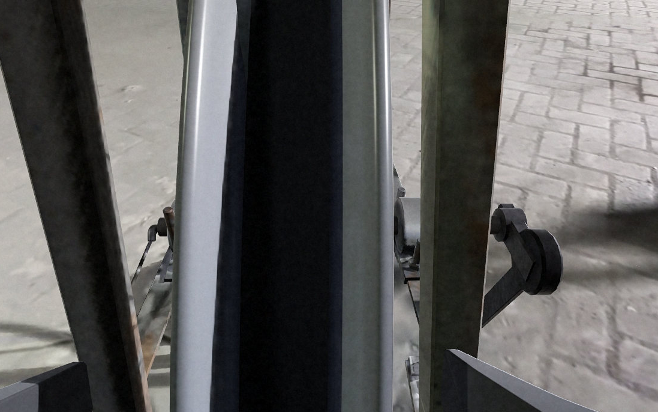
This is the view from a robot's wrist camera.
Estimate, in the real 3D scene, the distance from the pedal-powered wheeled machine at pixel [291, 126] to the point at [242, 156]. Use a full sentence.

The estimated distance from the point at [242, 156] to the pedal-powered wheeled machine at pixel [291, 126] is 0.012 m.

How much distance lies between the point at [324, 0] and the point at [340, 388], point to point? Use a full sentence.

The vector from the point at [324, 0] to the point at [340, 388] has a length of 0.082 m.

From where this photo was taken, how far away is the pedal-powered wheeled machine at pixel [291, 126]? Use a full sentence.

The camera is separated from the pedal-powered wheeled machine at pixel [291, 126] by 0.086 m.

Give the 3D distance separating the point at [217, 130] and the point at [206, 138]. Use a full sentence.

The distance of the point at [217, 130] from the point at [206, 138] is about 0.004 m.

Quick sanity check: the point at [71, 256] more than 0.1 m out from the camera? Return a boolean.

true

